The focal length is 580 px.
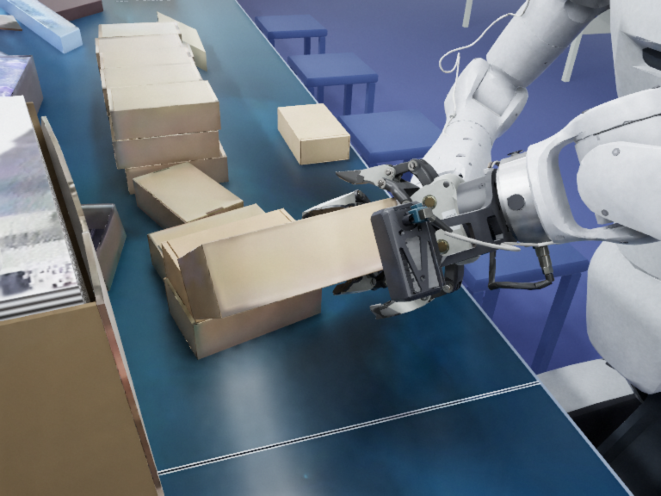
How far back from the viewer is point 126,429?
469mm

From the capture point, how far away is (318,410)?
70.6 centimetres

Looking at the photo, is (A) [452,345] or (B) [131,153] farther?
(B) [131,153]

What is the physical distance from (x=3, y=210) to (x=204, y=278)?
0.17m

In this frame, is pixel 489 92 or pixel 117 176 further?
pixel 117 176

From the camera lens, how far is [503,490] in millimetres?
628

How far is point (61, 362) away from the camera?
0.41m

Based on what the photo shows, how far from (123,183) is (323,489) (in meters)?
0.75

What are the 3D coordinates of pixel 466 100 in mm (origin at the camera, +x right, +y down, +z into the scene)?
(216, -235, 929)

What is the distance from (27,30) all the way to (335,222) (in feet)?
6.25

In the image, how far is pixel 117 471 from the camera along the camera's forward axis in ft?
1.61

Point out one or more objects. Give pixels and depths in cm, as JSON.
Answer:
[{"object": "flat brown box", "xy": [169, 204], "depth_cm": 97.0}, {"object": "stacked brown box", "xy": [182, 143], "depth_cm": 108.0}]

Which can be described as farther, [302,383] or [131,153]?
[131,153]

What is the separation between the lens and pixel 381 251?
422 millimetres

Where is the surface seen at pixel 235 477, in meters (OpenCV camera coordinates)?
(-0.102, 0.247, 0.628)

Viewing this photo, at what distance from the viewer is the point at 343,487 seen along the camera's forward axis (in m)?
0.62

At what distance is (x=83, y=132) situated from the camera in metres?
1.32

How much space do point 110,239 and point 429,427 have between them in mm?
557
